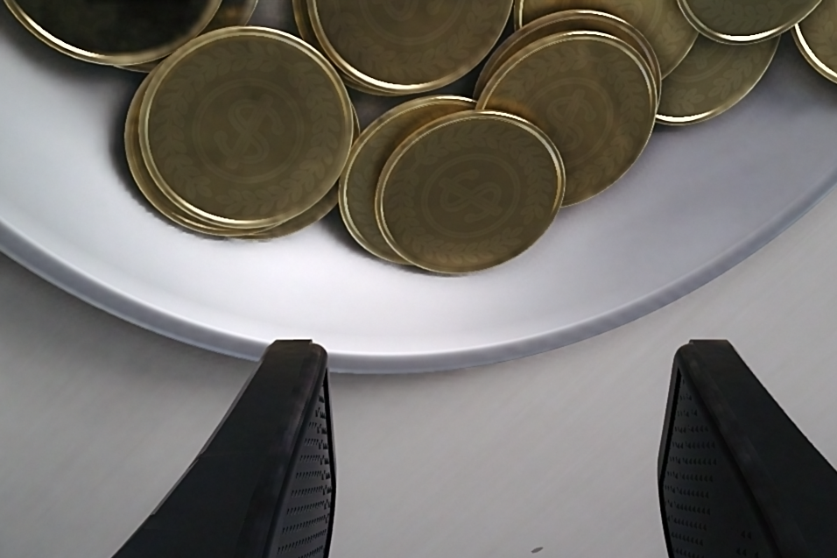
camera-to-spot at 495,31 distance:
18 cm.
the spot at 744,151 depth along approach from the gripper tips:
9 cm.
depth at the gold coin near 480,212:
19 cm.
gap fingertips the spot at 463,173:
7 cm.
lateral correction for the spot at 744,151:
Right 5 cm.
